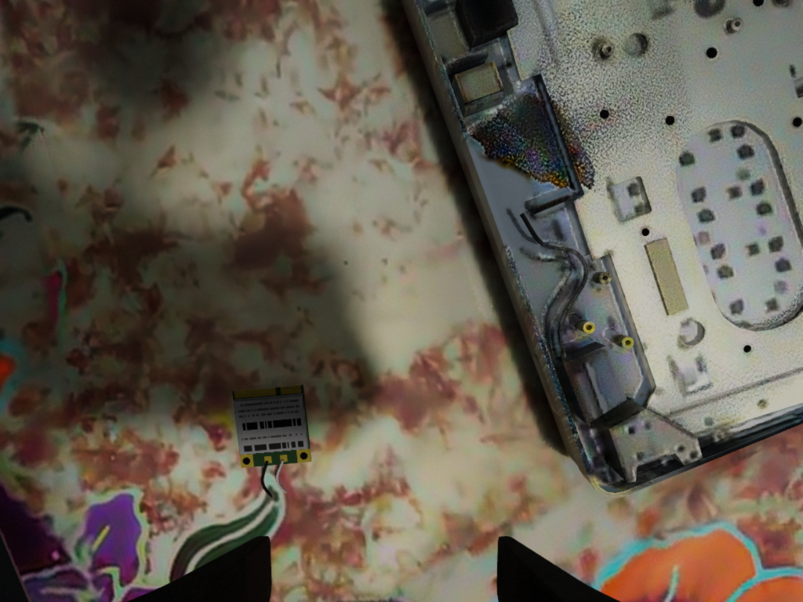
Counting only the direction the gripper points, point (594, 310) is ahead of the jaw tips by 54 millimeters.
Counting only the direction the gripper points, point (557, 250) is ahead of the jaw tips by 48 millimeters.
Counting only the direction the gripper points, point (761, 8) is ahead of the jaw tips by 54 millimeters.
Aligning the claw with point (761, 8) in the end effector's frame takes 115 millimeters right and 145 millimeters up.
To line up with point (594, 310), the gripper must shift right.
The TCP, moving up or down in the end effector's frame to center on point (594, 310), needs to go 51 millimeters up.
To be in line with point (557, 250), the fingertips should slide 53 millimeters right.
